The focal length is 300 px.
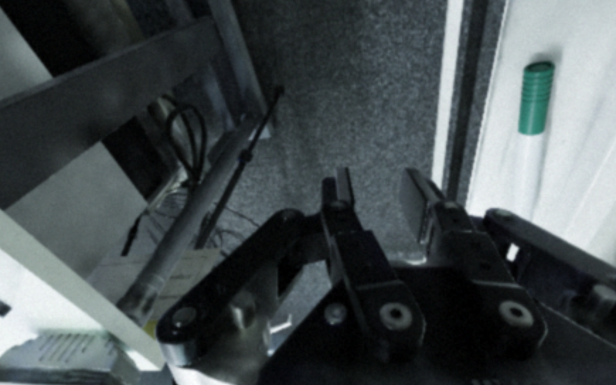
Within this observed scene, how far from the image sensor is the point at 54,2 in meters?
0.561

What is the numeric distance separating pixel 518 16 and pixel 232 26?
2.443 feet

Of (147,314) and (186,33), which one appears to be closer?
(147,314)

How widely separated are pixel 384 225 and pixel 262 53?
0.760 meters

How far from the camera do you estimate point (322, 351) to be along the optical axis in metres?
0.063

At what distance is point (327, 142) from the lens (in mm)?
986

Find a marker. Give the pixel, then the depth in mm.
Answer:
(518,204), 219 mm

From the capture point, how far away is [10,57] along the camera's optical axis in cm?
45.5

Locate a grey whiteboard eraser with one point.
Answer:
(29, 378)

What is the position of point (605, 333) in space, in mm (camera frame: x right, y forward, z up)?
(77, 68, -36)

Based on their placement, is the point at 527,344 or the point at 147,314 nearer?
the point at 527,344

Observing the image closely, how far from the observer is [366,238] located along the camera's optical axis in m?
0.086

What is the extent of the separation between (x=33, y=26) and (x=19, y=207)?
0.295 metres

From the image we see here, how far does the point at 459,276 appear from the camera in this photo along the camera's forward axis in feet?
0.253

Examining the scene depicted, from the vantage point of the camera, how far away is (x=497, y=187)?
9.07 inches

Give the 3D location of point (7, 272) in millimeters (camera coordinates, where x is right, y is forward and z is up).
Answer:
(-275, 314, -75)

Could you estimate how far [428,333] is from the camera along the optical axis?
2.55 inches

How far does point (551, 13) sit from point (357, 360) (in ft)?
0.685

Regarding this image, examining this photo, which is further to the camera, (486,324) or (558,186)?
(558,186)
